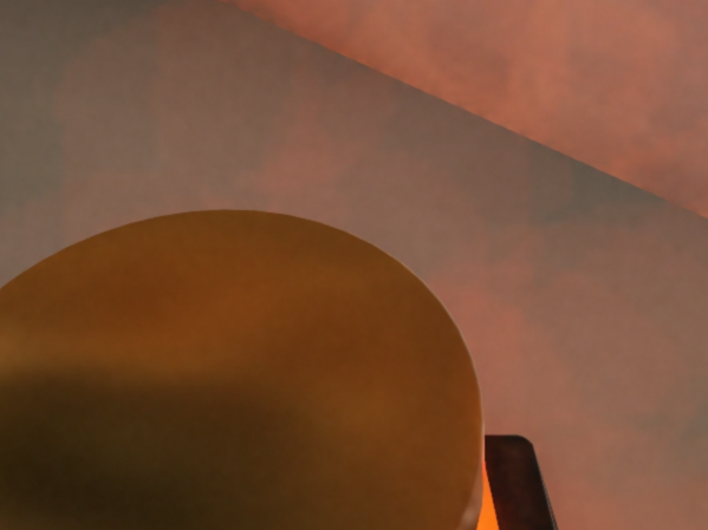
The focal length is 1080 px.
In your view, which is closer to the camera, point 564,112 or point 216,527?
point 216,527

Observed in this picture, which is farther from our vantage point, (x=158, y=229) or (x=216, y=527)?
(x=158, y=229)

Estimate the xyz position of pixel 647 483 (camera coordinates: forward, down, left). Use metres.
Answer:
(0.189, 0.038, -0.050)

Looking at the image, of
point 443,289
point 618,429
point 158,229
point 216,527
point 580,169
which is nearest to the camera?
point 216,527

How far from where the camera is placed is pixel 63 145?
0.267 meters

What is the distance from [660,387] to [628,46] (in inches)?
2.66

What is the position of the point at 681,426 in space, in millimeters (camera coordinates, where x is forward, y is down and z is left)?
(197, 29, -58)

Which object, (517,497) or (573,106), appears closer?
(517,497)

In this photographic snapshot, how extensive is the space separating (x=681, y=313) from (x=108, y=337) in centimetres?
12.6

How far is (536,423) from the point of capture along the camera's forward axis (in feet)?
0.655

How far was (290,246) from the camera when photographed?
0.449ft

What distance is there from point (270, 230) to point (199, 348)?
21mm

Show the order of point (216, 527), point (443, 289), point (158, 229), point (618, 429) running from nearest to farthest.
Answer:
point (216, 527)
point (158, 229)
point (618, 429)
point (443, 289)

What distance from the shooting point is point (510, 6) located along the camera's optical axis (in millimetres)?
231

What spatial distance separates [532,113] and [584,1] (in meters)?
0.036

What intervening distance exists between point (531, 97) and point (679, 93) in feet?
0.123

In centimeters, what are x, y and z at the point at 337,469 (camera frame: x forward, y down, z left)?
(11.3, 2.1, 0.2)

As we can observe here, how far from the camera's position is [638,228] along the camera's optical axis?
9.07 inches

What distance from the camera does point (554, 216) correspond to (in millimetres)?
235

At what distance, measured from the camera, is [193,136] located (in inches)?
10.41

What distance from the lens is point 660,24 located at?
208 millimetres

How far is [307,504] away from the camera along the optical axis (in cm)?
11.0

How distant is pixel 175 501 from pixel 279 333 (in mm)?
24
